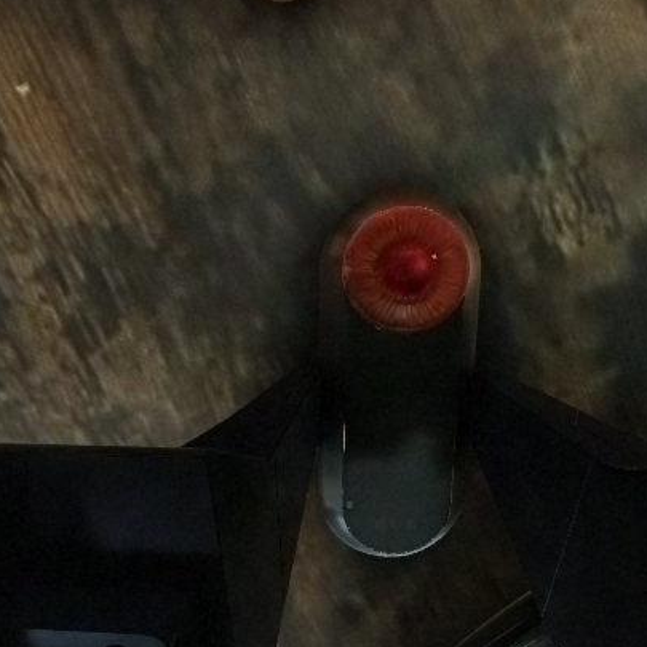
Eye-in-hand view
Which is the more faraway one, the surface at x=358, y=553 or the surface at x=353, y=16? surface at x=358, y=553
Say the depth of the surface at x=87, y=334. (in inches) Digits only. 4.5
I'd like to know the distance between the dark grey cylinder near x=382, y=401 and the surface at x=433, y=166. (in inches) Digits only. 2.6
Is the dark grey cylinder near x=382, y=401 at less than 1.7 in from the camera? No.
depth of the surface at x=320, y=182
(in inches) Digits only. 4.2
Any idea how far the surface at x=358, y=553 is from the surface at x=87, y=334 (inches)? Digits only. 4.2
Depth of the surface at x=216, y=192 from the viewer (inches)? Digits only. 4.2
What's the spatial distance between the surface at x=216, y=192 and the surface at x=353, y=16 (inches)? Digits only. 2.3
